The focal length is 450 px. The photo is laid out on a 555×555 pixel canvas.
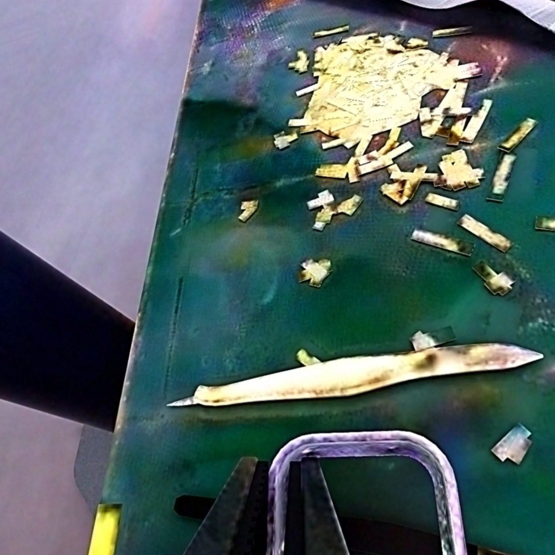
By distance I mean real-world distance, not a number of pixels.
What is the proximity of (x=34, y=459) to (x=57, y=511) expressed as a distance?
0.149m

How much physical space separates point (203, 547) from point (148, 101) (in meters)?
1.803

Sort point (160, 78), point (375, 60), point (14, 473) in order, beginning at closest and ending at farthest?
point (375, 60)
point (14, 473)
point (160, 78)

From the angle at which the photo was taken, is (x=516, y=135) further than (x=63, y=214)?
No

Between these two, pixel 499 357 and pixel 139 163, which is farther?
pixel 139 163

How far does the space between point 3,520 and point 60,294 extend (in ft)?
2.549

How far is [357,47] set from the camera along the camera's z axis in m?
0.293

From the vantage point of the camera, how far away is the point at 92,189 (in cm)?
151.9

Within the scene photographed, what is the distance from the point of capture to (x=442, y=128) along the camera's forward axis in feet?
0.791

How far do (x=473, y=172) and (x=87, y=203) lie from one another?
1.472 metres

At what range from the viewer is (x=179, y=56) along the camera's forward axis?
5.773 feet

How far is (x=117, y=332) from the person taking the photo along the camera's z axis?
66.9 cm

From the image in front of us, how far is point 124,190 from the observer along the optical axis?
57.83 inches

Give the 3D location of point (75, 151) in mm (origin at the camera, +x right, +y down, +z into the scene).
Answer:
(-726, -457, 1658)

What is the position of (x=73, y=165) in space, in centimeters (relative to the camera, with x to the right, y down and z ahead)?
(-71.4, -39.6, 161.8)

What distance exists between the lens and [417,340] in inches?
7.45

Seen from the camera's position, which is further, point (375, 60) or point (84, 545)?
point (84, 545)

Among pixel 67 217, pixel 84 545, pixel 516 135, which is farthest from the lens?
pixel 67 217

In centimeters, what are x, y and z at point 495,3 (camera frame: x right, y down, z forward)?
(13.9, -17.4, 27.7)

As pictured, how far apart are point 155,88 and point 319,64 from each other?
1.588 m

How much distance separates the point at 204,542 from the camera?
7.7 cm

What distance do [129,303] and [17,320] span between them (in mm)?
727

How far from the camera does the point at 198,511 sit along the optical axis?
18.2 centimetres
